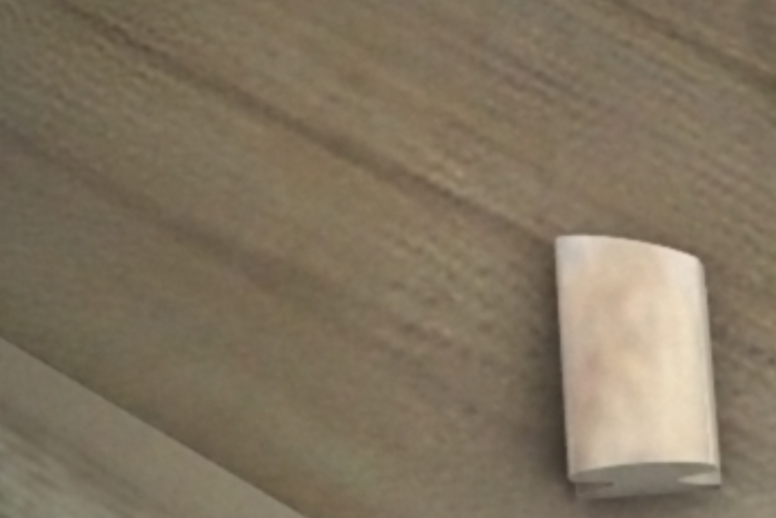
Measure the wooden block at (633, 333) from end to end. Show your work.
Actual size ≈ 5.6 cm
Endpoints: (627, 240), (646, 495)
Apparent size = √((646 - 627)² + (495 - 240)²) = 256 px
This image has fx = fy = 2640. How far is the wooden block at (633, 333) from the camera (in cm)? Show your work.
Distance from the camera = focal length · actual size / apparent size = 2640 · 5.6 / 256 = 57.7 cm
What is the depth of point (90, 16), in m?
0.62
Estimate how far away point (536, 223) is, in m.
0.60
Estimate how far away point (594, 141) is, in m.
0.61
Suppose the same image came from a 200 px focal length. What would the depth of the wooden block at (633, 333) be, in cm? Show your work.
Distance from the camera = focal length · actual size / apparent size = 200 · 5.6 / 256 = 4.4 cm
